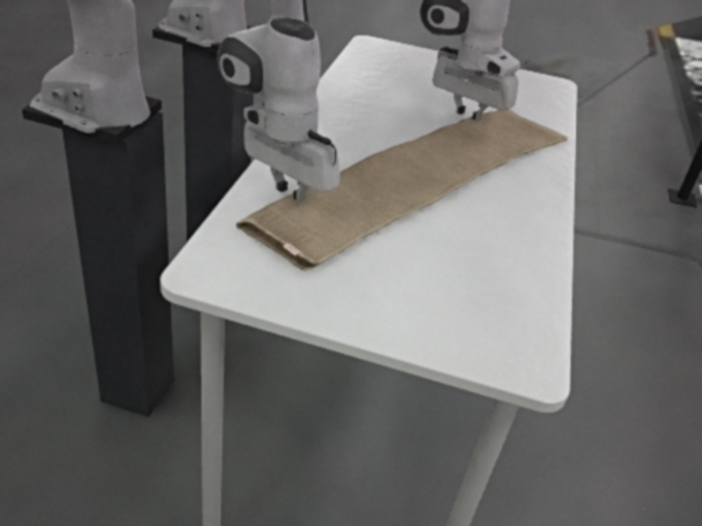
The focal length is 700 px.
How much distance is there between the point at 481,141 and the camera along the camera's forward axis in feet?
4.917

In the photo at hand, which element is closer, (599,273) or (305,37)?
(305,37)

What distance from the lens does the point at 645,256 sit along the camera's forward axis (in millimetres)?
2629

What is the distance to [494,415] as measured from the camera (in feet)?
3.507

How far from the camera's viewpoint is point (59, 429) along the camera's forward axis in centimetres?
177.8

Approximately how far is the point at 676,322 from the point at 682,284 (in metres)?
0.236

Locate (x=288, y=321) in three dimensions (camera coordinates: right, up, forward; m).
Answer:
(-0.089, -0.083, 1.001)

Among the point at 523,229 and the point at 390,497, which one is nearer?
the point at 523,229

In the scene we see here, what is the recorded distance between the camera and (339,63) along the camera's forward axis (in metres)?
1.758

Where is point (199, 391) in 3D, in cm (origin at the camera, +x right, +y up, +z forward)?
(-41.5, -35.1, 191.9)

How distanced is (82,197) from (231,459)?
0.741m

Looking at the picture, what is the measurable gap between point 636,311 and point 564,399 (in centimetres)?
156.8

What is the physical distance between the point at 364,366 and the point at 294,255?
0.997 metres

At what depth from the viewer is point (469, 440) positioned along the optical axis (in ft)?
6.126

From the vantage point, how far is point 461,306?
3.529 ft

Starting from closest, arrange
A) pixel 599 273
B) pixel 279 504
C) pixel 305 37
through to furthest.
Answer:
pixel 305 37 → pixel 279 504 → pixel 599 273

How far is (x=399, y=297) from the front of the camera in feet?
3.519

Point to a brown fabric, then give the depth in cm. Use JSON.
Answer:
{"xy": [321, 223], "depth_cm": 118.0}
